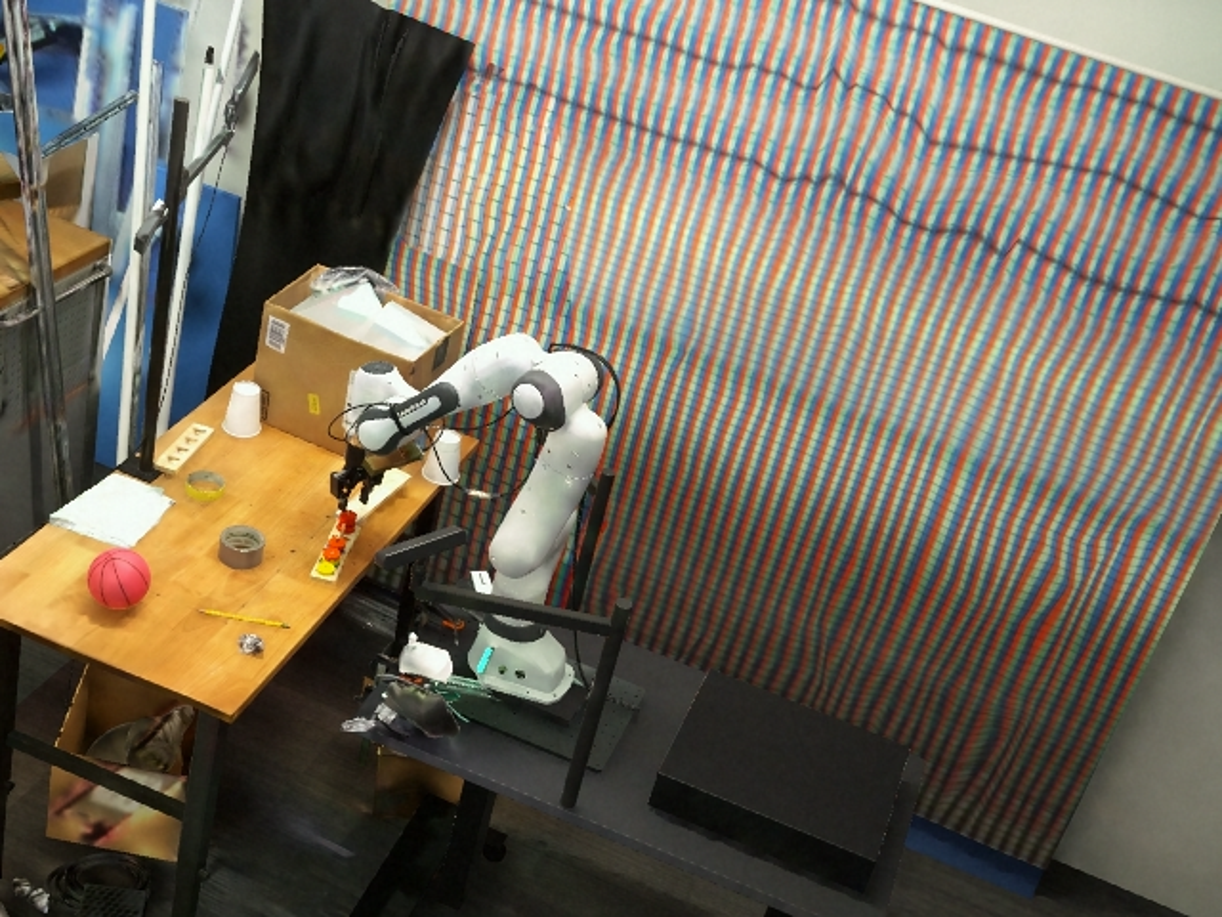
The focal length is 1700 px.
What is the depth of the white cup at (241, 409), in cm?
392.5
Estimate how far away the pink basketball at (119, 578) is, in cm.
316.1
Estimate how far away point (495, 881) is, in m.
4.073
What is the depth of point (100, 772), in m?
3.392
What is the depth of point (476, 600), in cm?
304.1
